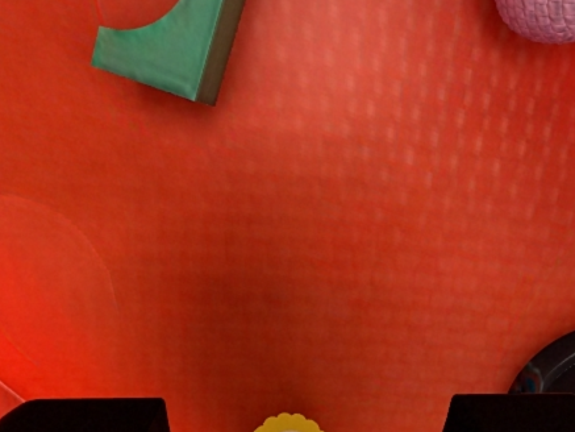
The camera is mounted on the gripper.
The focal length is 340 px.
<question>I want the one farther from the camera, the spot at pixel (309, 387) or the green block @ (171, 66).
(A) the spot at pixel (309, 387)
(B) the green block @ (171, 66)</question>
<answer>(A) the spot at pixel (309, 387)</answer>
<question>I want the one farther from the camera, the spot at pixel (361, 418) or the spot at pixel (244, 82).
(A) the spot at pixel (244, 82)
(B) the spot at pixel (361, 418)</question>
<answer>(B) the spot at pixel (361, 418)</answer>
<question>what is distance between the green block @ (171, 66) and the spot at pixel (244, 82)
(A) 0.034 metres
(B) 0.067 metres
(C) 0.017 metres</question>
<answer>(A) 0.034 metres</answer>
